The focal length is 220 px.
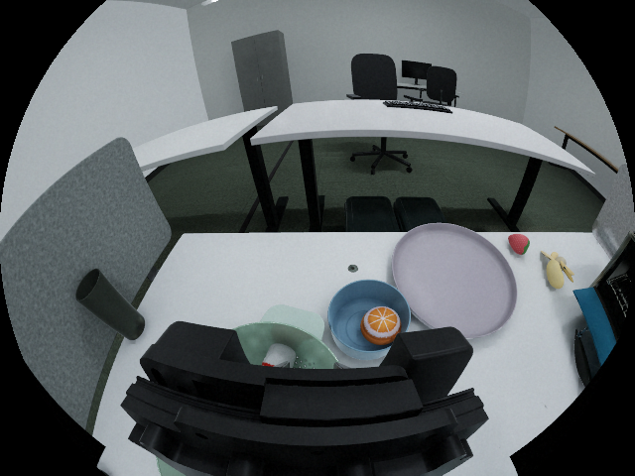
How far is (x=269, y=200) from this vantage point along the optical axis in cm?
127.0

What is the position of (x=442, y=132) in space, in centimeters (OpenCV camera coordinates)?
(39.5, -33.5, 56.3)

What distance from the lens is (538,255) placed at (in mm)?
350

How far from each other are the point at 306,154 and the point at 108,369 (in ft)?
5.52

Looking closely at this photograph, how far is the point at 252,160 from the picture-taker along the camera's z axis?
1088 mm

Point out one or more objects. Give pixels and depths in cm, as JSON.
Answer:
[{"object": "plate", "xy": [451, 279], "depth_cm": 35.1}, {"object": "computer keyboard", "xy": [428, 107], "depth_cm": 86.7}]

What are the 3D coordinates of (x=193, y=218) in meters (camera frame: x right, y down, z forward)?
(-1.054, -0.165, 1.663)

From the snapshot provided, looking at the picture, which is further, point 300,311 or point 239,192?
point 239,192

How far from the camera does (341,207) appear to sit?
5.077 ft

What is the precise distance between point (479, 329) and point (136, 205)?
2.447ft

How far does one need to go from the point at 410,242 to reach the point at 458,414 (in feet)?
1.43

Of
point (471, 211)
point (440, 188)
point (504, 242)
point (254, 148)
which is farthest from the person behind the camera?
point (440, 188)

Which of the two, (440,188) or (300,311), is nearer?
(300,311)

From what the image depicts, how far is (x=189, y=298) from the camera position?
0.38 meters

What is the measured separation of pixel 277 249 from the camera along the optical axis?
461 mm

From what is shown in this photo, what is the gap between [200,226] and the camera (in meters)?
1.56

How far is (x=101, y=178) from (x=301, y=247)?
471 millimetres

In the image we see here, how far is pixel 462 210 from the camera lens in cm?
140.8
